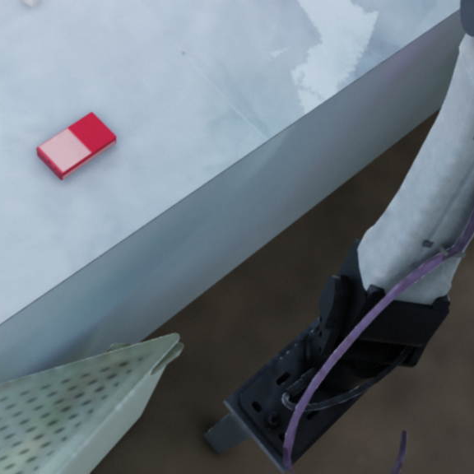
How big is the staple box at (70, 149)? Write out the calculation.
Real size ≈ 6.6 cm
Edges: (51, 163), (105, 125)
Apparent size = √((105 − 51)² + (163 − 125)²) = 66 px
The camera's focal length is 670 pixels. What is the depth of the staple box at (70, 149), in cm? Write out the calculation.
Distance = focal length × real size ÷ apparent size = 670 × 6.6 ÷ 66 = 67.0 cm
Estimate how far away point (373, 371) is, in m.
0.56
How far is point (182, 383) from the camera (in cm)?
119.4
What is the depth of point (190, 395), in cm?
118.9
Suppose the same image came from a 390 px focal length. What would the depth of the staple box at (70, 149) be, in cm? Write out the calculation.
Distance = focal length × real size ÷ apparent size = 390 × 6.6 ÷ 66 = 39.0 cm
